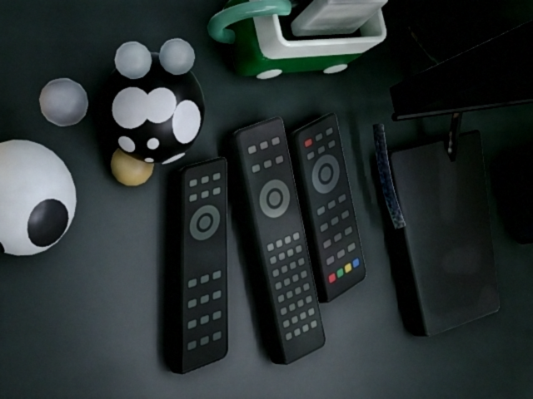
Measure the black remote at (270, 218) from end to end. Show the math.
Physical size ≈ 19.4 cm
Opposite edges: (252, 124), (299, 359)
Size in the image = √((299 − 252)² + (359 − 124)²) = 240 px
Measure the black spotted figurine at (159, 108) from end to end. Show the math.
Physical size ≈ 7.5 cm
Opposite edges: (102, 118), (203, 101)
Size in the image = √((203 − 102)² + (118 − 101)²) = 102 px
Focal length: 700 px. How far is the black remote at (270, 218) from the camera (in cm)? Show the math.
Depth = focal length × physical size ÷ size in the image = 700 × 19.4 ÷ 240 = 56.6 cm
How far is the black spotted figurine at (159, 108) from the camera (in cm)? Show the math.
Depth = focal length × physical size ÷ size in the image = 700 × 7.5 ÷ 102 = 51.5 cm
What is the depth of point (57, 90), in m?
0.450
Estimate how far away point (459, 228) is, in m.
0.666
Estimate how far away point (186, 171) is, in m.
0.543
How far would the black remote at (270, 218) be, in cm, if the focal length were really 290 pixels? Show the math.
Depth = focal length × physical size ÷ size in the image = 290 × 19.4 ÷ 240 = 23.4 cm
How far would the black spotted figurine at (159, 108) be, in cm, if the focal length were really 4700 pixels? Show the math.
Depth = focal length × physical size ÷ size in the image = 4700 × 7.5 ÷ 102 = 345.6 cm
